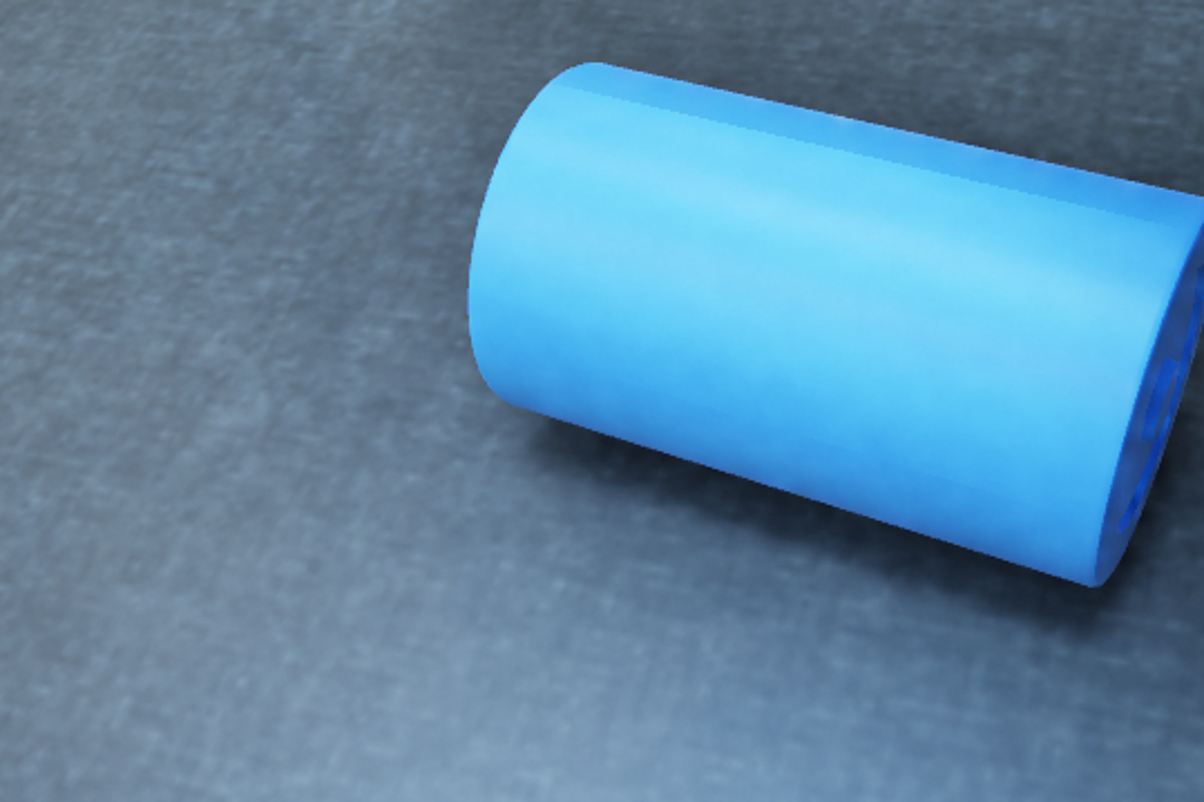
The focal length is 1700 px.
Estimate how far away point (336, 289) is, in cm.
18.7
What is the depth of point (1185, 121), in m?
0.182
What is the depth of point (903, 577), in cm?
15.5
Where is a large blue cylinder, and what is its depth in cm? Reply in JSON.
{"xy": [803, 296], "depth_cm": 13.6}
